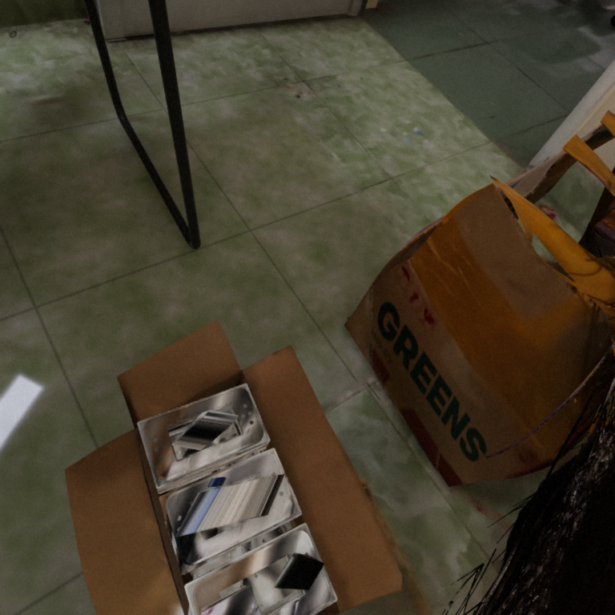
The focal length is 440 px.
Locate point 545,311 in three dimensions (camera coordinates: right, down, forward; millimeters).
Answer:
(242, 4, 444)

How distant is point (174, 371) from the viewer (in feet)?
1.661

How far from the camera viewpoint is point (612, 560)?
11.90 inches

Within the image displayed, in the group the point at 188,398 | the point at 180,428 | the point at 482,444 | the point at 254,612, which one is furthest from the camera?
the point at 482,444

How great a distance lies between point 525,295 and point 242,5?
119.9cm

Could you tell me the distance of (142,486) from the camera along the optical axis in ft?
1.498

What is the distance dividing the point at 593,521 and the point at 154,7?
60.5 cm

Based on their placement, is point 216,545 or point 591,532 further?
point 216,545

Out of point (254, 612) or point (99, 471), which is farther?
point (99, 471)

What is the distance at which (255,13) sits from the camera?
4.135 feet

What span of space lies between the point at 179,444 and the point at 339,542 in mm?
190

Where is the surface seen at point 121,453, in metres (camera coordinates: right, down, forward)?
(-0.200, 0.157, 0.471)

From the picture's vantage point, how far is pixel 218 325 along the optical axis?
524 millimetres

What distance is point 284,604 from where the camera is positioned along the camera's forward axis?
0.400 m

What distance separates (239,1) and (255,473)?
127.8cm

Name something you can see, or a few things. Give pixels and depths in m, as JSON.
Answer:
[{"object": "black block", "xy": [294, 576], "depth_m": 0.380}]

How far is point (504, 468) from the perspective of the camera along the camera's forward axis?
0.576 m

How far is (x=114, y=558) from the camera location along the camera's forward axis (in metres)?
0.412
